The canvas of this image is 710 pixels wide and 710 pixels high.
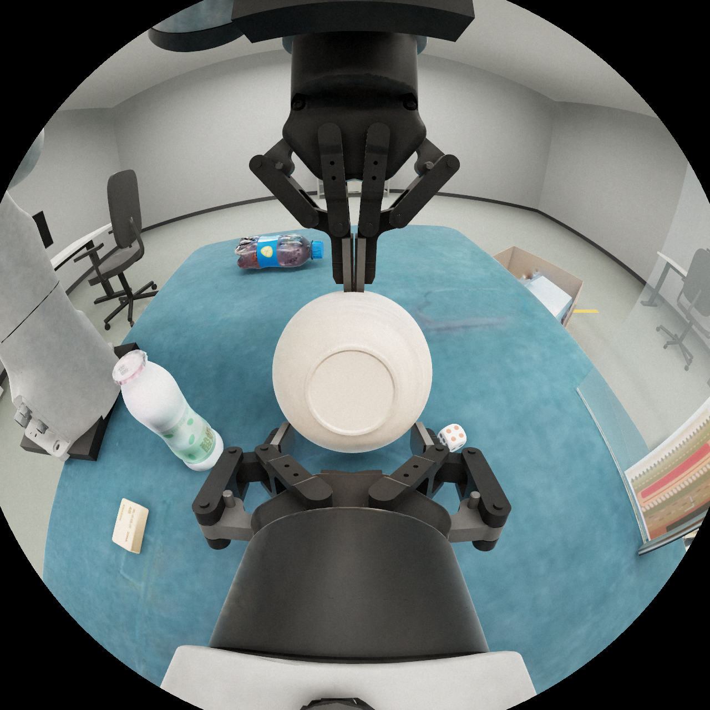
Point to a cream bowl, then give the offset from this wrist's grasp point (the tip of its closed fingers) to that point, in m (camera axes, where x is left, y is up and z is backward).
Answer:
(345, 377), offset (0.003, 0.045, 0.056)

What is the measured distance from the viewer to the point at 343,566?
45 mm

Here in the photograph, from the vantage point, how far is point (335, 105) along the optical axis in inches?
3.98

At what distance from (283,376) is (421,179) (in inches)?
5.49

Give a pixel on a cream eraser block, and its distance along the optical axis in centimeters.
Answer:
(124, 526), 12.2 centimeters

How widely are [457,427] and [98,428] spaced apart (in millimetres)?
356

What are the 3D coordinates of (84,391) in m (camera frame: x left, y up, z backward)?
(0.283, -0.038, -0.173)

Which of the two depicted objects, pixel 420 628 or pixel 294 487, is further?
pixel 294 487

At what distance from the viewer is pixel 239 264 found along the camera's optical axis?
15.84 inches

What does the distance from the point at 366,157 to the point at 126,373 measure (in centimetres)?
17.9

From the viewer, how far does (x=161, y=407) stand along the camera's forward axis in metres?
0.13

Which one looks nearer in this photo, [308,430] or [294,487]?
[294,487]

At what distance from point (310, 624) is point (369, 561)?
2.0 centimetres

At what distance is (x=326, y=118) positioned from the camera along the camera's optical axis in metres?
0.11

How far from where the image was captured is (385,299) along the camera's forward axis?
16.9 centimetres

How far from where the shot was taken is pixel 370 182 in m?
0.12

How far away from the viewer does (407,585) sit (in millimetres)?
41

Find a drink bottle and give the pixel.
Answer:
(274,249)

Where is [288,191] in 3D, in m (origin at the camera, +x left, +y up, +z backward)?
(0.038, 0.095, -0.131)

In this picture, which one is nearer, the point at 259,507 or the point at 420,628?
the point at 420,628

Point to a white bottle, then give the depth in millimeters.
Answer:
(143, 392), 118 millimeters
